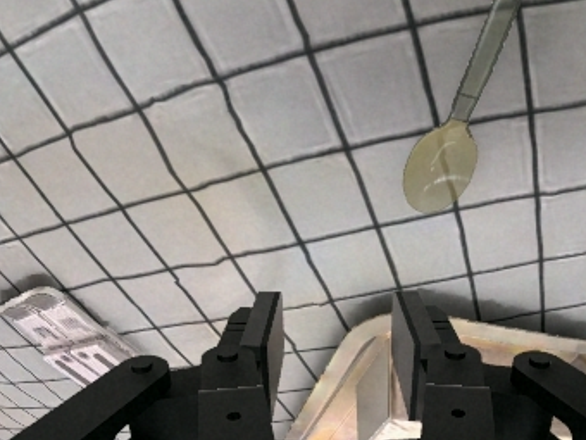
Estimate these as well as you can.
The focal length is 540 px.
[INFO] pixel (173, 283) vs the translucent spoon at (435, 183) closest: The translucent spoon at (435, 183).
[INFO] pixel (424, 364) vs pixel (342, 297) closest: Pixel (424, 364).
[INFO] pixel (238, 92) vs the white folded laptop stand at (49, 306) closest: Pixel (238, 92).
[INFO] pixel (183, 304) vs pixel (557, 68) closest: Pixel (557, 68).
